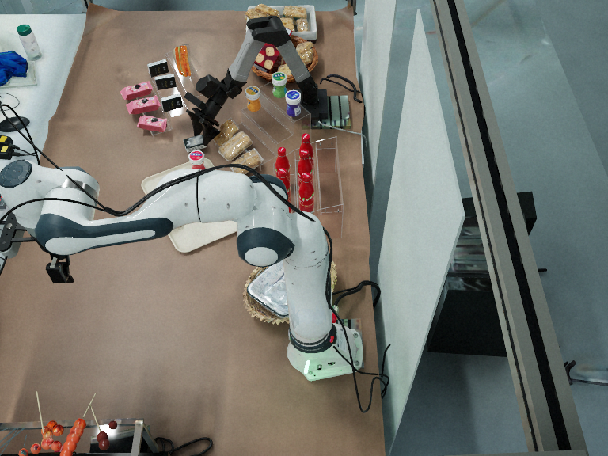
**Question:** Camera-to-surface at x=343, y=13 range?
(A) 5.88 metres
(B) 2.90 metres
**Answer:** B

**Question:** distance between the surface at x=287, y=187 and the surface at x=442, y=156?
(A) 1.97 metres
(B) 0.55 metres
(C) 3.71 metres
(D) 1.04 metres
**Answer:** D

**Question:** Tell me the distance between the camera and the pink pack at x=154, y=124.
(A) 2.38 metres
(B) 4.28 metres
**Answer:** A

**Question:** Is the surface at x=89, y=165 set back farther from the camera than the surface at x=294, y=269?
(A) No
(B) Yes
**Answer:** B

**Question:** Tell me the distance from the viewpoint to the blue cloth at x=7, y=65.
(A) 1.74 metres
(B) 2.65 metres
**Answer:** B

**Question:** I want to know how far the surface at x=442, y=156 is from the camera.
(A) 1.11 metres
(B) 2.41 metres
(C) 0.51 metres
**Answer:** A

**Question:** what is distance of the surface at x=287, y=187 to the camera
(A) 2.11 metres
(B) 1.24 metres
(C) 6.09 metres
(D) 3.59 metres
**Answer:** A

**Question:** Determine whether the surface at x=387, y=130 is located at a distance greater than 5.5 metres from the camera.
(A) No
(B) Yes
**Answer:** A

